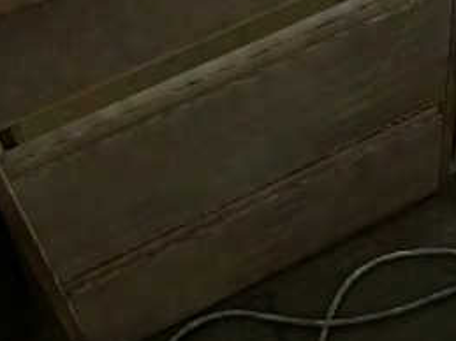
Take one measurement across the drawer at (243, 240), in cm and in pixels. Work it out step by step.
Actual size ≈ 60.4 cm
Edge pixels: (79, 322), (441, 142)
Apparent size = √((441 − 79)² + (322 − 142)²) = 404 px
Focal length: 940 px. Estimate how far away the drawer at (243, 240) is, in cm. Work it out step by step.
Distance from the camera = focal length × actual size / apparent size = 940 × 60.4 / 404 = 140.5 cm
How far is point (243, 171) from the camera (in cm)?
126.2
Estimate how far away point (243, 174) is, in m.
1.27
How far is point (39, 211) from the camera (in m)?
1.13
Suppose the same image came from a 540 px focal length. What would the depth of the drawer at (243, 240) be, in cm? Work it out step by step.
Distance from the camera = focal length × actual size / apparent size = 540 × 60.4 / 404 = 80.7 cm
